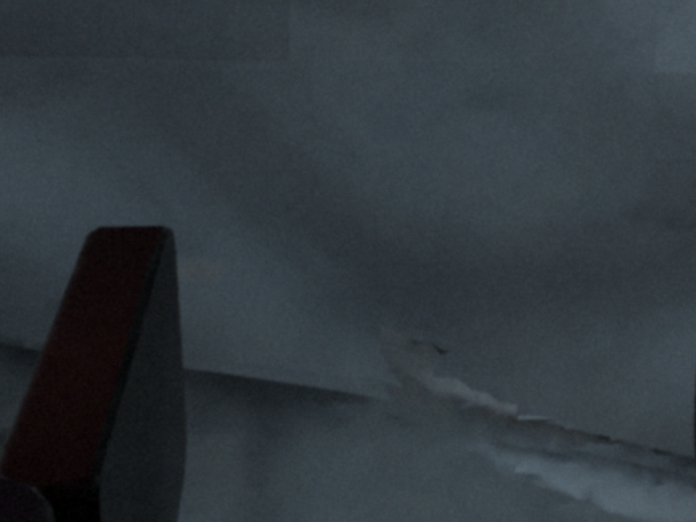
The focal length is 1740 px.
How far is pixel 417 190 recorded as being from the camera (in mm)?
222

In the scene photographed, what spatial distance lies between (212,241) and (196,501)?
0.157ft

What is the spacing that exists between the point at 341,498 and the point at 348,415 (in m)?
0.01

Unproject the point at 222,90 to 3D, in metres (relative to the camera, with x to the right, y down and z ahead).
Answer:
(-0.015, -0.021, 0.215)

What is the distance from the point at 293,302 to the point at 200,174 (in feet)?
0.08

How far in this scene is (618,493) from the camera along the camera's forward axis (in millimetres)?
244

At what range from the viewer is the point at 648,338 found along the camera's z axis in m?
0.23

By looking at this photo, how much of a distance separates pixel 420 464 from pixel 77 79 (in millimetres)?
75

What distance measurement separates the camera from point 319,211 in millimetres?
225

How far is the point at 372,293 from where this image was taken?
0.766ft

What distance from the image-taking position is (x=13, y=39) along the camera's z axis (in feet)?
0.69

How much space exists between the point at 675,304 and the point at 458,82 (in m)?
0.04

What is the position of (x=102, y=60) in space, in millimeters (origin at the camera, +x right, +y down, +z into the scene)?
(-30, -24, 212)

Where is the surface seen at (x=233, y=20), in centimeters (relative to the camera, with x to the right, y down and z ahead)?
(-1.4, -2.9, 20.9)

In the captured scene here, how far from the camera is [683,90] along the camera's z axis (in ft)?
0.70

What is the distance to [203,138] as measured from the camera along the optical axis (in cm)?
21.9

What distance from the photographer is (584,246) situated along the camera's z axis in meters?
0.23
